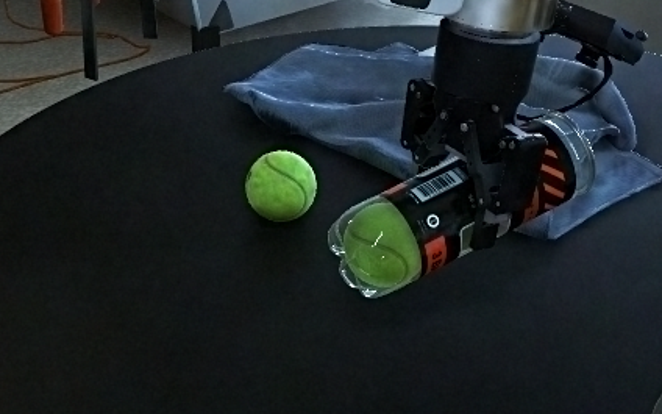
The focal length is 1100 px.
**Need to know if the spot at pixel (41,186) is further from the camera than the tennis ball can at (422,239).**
Yes.

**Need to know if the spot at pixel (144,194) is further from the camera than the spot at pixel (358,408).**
Yes.

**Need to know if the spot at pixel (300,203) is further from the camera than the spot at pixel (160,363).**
Yes.

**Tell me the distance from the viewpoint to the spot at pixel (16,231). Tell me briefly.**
I'd estimate 40.5 inches.

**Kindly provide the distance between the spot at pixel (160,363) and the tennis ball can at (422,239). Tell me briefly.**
About 9.1 inches.

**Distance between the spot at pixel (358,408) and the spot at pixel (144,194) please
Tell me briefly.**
Best guess: 14.4 inches.

